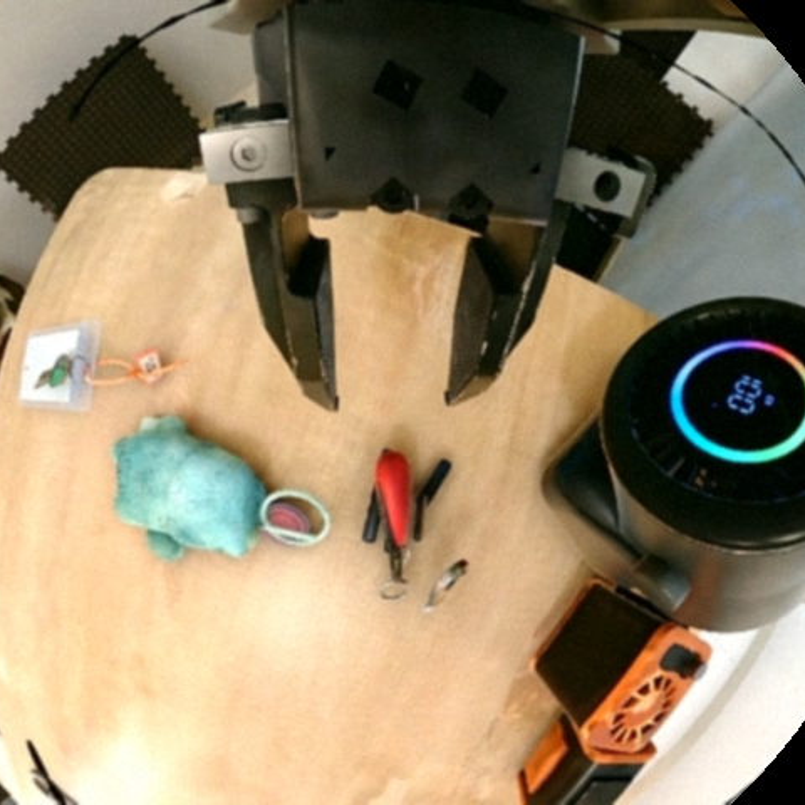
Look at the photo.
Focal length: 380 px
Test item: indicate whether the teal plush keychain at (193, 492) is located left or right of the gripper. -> Left
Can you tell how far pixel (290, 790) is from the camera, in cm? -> About 19.2 cm
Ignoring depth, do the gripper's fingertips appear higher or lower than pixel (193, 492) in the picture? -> Higher
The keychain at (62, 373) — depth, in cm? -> About 20.3 cm
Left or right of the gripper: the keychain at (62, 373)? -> Left
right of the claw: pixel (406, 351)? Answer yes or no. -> Yes
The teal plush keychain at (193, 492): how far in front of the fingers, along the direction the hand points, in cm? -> About 7.7 cm
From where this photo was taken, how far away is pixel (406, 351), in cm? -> About 22.9 cm
